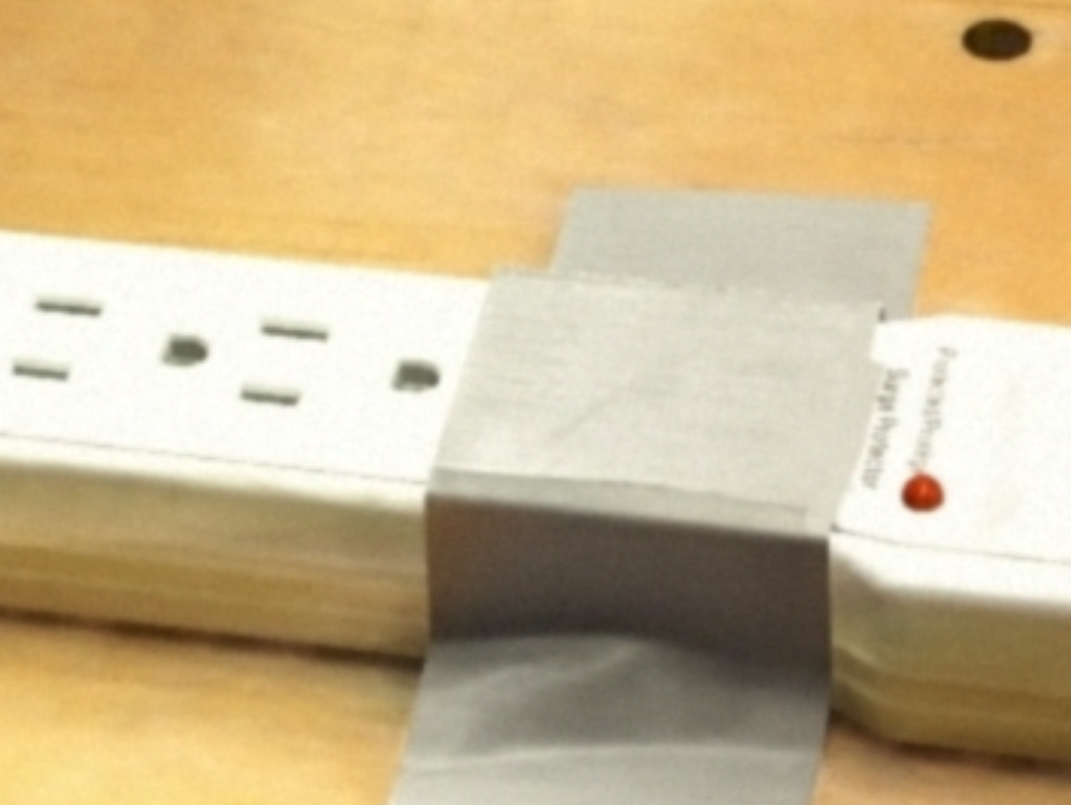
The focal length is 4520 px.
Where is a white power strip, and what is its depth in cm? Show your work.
Location: (7, 452)
Edge pixels: (75, 614), (120, 245)
Apparent size = √((120 − 75)² + (614 − 245)²) = 372 px
True size ≈ 4.7 cm
Distance = focal length × true size ÷ apparent size = 4520 × 4.7 ÷ 372 = 57.1 cm
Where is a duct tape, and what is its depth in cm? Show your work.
Location: (664, 652)
Edge pixels: (418, 686), (816, 777)
Apparent size = √((816 − 418)² + (777 − 686)²) = 408 px
True size ≈ 4.8 cm
Distance = focal length × true size ÷ apparent size = 4520 × 4.8 ÷ 408 = 53.2 cm
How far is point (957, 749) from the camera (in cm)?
52.4
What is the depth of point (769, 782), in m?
0.520
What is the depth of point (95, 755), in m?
0.535
